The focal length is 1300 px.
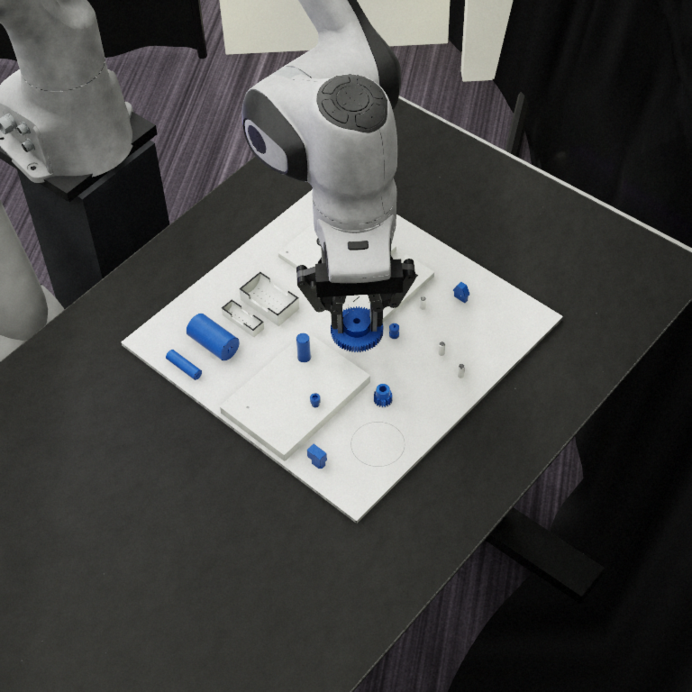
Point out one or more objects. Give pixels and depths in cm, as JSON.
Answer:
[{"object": "thick blue cylinder", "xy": [217, 335], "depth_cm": 155.2}]

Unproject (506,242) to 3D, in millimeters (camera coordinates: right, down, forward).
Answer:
(209, -134, 1687)

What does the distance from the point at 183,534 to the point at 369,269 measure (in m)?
0.366

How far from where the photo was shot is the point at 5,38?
3.033m

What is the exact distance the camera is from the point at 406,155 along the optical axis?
1.793 metres

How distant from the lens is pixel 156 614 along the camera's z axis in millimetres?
1369

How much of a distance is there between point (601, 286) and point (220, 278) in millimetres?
482

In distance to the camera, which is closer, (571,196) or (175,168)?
(571,196)

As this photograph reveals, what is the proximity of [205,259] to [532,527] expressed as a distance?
2.838 feet

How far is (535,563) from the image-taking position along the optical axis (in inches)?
86.59

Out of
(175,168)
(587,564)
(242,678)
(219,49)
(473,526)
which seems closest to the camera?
(242,678)

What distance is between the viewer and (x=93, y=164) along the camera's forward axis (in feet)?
5.760

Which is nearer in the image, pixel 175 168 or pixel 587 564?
pixel 587 564

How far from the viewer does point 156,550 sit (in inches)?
55.75

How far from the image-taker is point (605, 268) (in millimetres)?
1656

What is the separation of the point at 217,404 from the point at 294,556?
22.2 cm

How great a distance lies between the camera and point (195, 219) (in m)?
1.726

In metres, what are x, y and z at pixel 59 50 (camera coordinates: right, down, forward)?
(-0.356, -0.367, 1.614)
